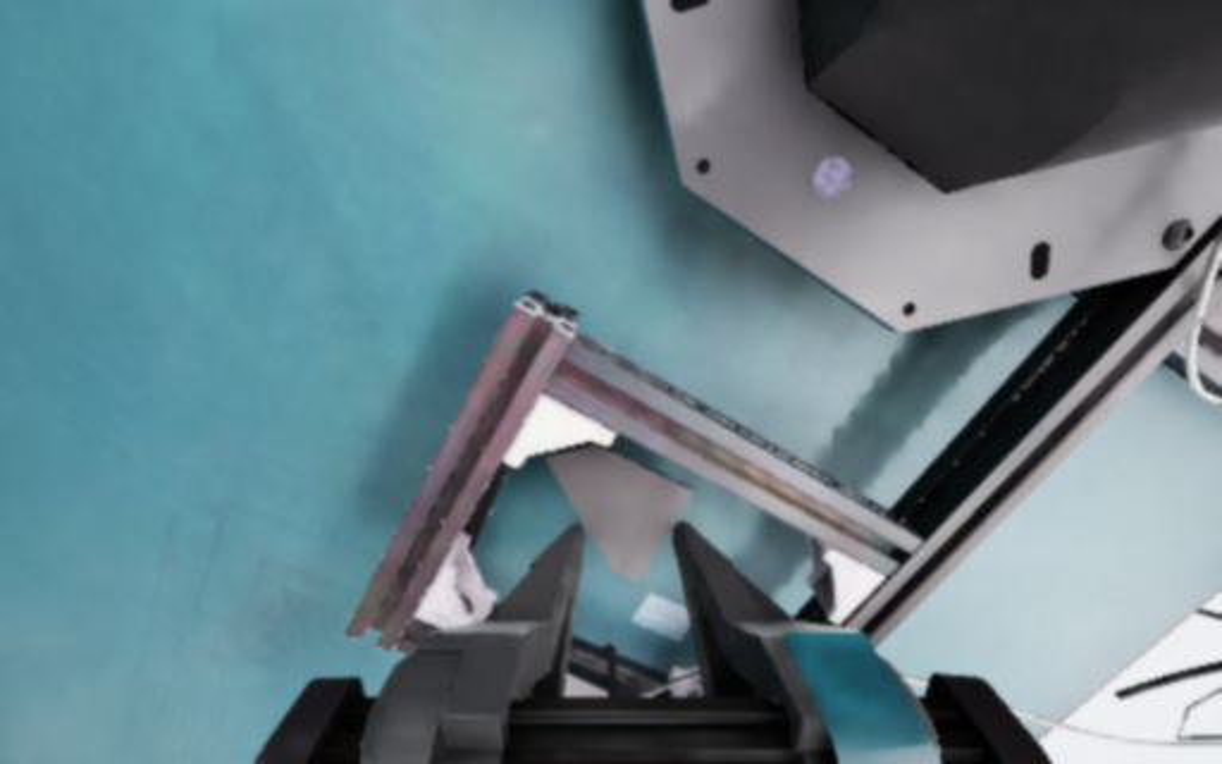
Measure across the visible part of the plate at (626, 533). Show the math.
Real span ≈ 5.5 cm
Edges: (551, 469), (665, 537)
Span in the image = √((665 - 551)² + (537 - 469)²) = 133 px
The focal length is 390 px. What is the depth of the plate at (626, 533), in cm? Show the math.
Distance = focal length · real span / span in the image = 390 · 5.5 / 133 = 16.1 cm
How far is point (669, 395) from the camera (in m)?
0.126
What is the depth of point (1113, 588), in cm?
20.5
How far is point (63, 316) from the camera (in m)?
0.158
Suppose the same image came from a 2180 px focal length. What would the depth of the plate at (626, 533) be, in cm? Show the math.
Distance = focal length · real span / span in the image = 2180 · 5.5 / 133 = 90.2 cm
